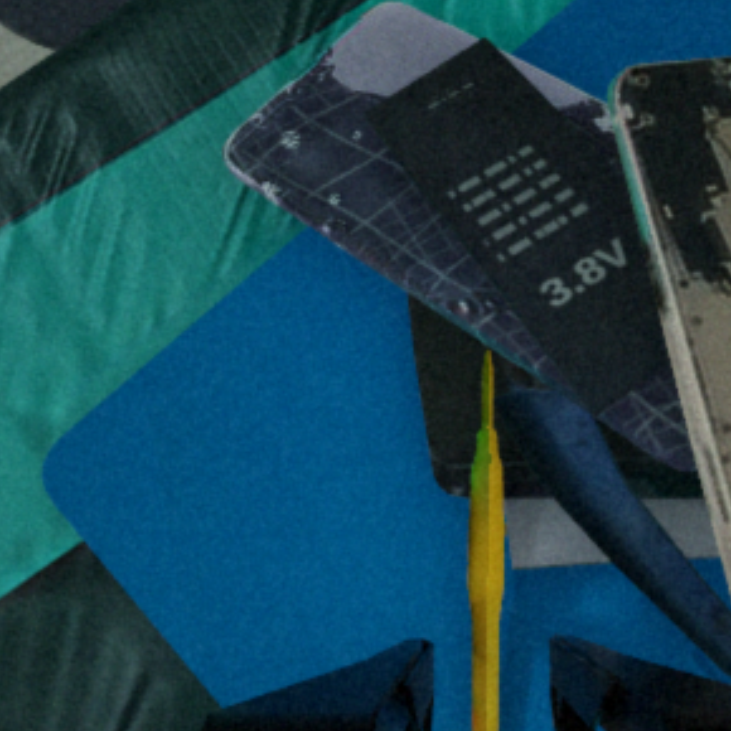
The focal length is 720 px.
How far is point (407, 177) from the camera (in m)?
0.191
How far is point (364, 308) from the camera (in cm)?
21.2
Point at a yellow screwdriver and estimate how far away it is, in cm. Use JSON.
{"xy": [485, 656], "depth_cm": 17.7}
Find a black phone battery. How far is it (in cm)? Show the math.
Location: (485, 137)
Opposite edges: (479, 266), (612, 165)
Apparent size = sqrt((612 - 479)^2 + (266 - 165)^2) = 167 px
Physical size: about 4.3 cm
Depth = focal length * physical size / apparent size = 720 * 4.3 / 167 = 18.5 cm
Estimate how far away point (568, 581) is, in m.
0.197
